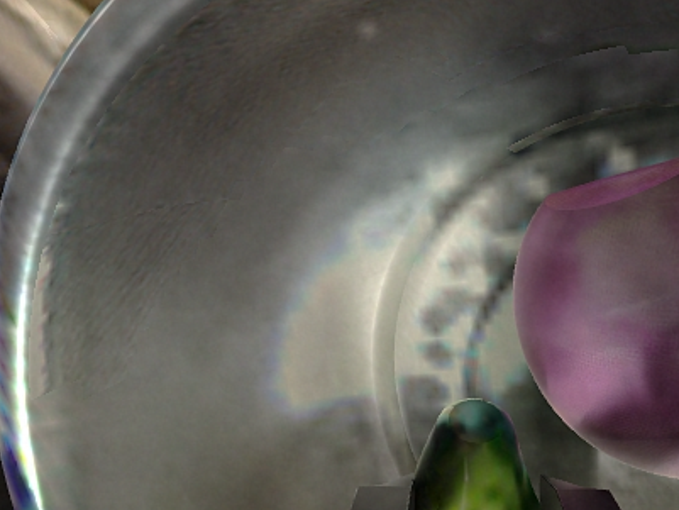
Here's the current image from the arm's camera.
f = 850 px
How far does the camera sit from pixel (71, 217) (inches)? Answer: 7.4 inches
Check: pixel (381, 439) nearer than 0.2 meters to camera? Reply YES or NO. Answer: NO
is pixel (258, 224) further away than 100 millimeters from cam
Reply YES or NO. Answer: YES
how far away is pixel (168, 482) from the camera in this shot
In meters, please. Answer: 0.260 meters
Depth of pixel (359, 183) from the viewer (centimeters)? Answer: 23.3 centimeters
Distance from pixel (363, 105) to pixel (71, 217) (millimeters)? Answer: 71 millimeters
